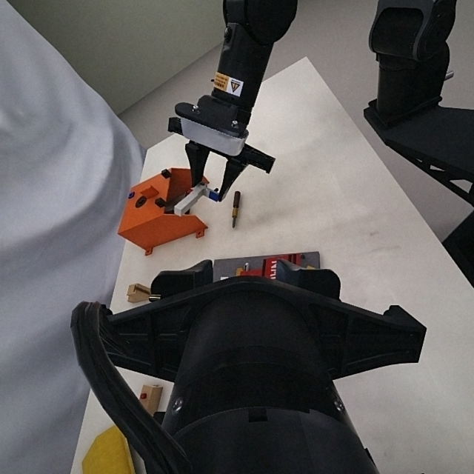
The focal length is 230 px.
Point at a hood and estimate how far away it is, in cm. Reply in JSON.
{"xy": [136, 218], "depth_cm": 56.7}
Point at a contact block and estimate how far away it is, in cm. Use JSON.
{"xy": [143, 294], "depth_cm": 52.3}
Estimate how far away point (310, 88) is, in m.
0.66
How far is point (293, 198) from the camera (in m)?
0.49
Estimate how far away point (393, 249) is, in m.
0.35
